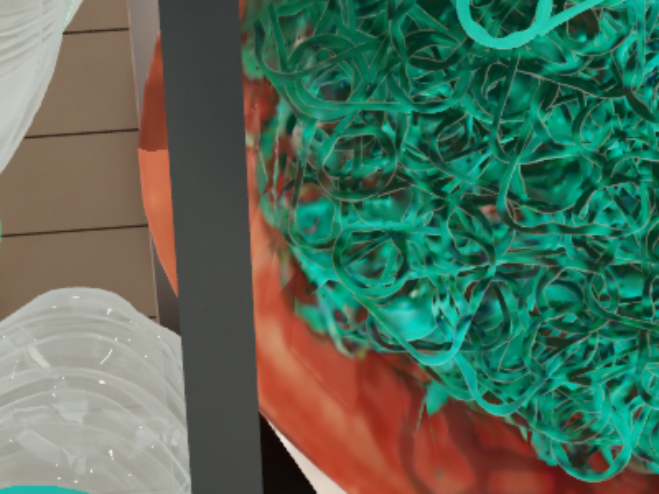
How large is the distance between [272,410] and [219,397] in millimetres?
179

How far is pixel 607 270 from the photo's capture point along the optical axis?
0.527 m

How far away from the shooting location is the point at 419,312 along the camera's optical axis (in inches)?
22.54

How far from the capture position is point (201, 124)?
12.81 inches

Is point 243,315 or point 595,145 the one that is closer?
point 243,315

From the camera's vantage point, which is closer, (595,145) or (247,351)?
(247,351)

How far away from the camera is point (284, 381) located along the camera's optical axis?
53.7cm

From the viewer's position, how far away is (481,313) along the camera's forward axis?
568 mm

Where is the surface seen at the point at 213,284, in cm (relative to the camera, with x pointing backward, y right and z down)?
(-34.1, -2.9, 0.9)

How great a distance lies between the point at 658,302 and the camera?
54.6 centimetres

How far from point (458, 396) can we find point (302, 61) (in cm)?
15.7

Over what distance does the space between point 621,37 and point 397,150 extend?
0.094 metres

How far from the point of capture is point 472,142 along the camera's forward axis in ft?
1.765

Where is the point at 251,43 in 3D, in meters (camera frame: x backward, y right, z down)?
(-0.515, -0.030, -0.078)

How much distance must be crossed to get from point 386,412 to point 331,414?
3.0 centimetres

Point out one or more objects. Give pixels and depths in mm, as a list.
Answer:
- dark conveyor guide rails (190, 104): 323 mm

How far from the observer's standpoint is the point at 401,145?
1.702 ft
